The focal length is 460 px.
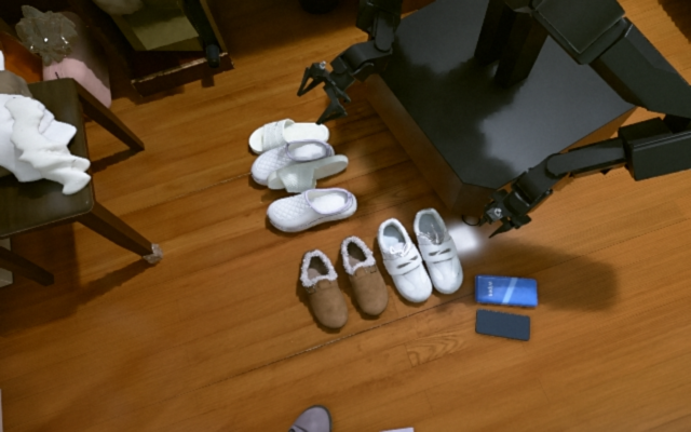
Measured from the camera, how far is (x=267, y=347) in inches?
52.24

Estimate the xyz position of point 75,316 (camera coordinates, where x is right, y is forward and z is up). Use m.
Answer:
(-0.813, 1.395, -0.303)

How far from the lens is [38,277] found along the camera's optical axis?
1355 millimetres

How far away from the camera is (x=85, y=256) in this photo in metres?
1.461

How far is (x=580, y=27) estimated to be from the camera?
0.793m

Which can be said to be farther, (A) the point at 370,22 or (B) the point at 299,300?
(B) the point at 299,300

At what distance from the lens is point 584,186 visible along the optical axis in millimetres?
1437

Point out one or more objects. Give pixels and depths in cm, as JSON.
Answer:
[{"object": "cream slide", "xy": [297, 177], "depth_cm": 139.9}, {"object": "white clog", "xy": [317, 201], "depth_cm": 143.1}, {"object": "white sneaker", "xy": [402, 264], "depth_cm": 129.8}, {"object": "tan shoe", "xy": [325, 288], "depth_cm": 129.8}]

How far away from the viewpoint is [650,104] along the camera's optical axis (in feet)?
2.859

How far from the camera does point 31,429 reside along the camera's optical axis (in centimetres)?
128.9

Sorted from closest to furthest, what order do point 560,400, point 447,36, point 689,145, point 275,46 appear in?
point 689,145 → point 560,400 → point 447,36 → point 275,46

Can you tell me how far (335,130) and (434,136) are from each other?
42.0 centimetres

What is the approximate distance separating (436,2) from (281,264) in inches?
36.55

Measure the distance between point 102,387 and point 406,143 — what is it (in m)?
1.137

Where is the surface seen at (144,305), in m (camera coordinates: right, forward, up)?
(-0.605, 1.394, -0.267)

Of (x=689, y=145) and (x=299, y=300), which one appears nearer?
(x=689, y=145)

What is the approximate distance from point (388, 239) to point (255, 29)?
3.154 ft

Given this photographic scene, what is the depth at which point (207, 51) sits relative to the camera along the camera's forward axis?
1.564 m
